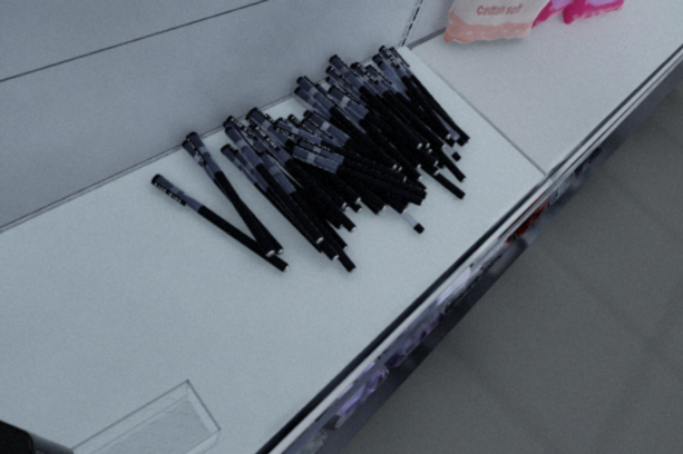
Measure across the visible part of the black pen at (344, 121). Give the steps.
True size ≈ 15.1 cm
Endpoints: (298, 76), (394, 170)
Size in the image = √((394 − 298)² + (170 − 76)²) = 134 px
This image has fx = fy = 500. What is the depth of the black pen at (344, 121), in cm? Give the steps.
Depth = focal length × true size ÷ size in the image = 500 × 15.1 ÷ 134 = 56.3 cm
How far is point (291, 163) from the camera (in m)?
0.51
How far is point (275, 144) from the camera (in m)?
0.51
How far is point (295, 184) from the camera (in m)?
0.51
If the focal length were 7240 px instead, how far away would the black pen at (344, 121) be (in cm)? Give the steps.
Depth = focal length × true size ÷ size in the image = 7240 × 15.1 ÷ 134 = 815.9 cm
